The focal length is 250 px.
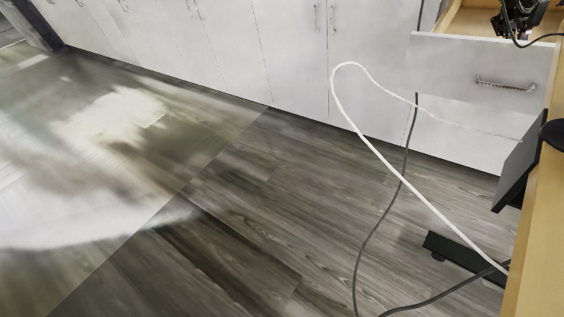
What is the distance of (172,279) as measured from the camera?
43.98 inches

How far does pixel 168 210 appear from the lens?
4.534 feet

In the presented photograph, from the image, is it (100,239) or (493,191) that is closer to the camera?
(493,191)

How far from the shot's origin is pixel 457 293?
915mm

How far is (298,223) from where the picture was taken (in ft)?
3.950

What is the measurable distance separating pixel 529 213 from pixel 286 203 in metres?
1.114

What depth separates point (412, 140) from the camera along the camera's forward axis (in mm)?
1236

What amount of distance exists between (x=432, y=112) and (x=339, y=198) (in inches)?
22.65

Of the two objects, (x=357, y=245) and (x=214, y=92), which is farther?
(x=214, y=92)

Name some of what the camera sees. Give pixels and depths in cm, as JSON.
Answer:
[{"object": "cabinet door", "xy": [291, 81], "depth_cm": 144.6}]

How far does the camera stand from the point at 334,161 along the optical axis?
1.429 meters

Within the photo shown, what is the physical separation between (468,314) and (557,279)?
0.957m

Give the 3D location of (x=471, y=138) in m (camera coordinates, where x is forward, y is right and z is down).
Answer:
(1.056, 0.813, -0.087)

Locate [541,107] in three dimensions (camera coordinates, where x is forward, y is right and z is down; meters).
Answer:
(0.562, 0.594, -0.117)

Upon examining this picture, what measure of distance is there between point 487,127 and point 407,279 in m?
0.688

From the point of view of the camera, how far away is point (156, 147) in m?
1.781

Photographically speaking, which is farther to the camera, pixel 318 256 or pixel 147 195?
pixel 147 195

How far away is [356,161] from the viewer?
140.7 cm
